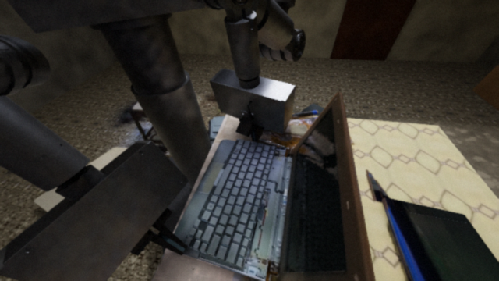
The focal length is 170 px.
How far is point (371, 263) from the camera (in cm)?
12.8
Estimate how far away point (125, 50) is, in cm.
35.4
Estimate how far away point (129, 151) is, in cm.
22.0
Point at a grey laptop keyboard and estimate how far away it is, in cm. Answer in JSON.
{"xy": [231, 217], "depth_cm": 31.1}
